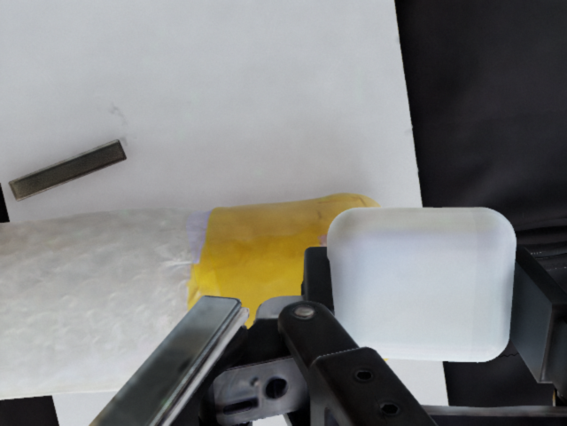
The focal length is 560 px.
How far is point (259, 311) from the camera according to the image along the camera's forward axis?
0.439ft

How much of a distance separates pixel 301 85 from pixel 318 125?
0.020 meters

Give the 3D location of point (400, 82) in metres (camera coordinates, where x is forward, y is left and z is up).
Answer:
(0.257, -0.054, 0.060)

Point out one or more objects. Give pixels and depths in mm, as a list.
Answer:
- flat dark bar (35, 180): 267 mm

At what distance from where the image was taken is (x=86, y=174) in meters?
0.266

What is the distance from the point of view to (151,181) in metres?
0.269

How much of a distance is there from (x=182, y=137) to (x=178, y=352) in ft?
0.580

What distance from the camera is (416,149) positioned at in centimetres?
26.8

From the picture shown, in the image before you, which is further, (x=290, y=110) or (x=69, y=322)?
(x=290, y=110)

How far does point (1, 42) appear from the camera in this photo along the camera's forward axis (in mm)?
262

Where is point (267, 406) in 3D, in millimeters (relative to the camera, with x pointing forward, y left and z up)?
(121, 3, -42)

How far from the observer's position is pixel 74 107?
265 mm

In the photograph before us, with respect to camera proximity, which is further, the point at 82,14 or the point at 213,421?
the point at 82,14

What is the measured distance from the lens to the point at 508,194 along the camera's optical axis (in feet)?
0.877

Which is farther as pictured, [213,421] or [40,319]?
[40,319]

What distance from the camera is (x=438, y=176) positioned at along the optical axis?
26.8cm

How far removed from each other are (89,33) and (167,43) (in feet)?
0.122

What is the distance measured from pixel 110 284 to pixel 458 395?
18.6 cm
